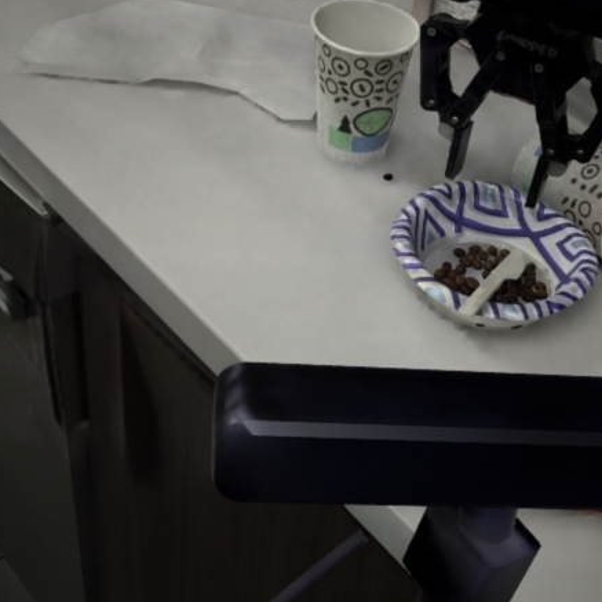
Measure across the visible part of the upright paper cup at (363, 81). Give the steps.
Physical size ~ 7.0 cm
Edge pixels: (317, 81), (405, 81)
Size in pixels = 405 - 317 = 88 px
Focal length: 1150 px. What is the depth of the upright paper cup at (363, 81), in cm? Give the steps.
Depth = focal length * physical size / size in pixels = 1150 * 7.0 / 88 = 91.5 cm
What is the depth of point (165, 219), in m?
0.874
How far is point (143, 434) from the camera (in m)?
1.013
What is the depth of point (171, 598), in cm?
111.6
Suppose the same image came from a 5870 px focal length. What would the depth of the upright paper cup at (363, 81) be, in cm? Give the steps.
Depth = focal length * physical size / size in pixels = 5870 * 7.0 / 88 = 466.9 cm
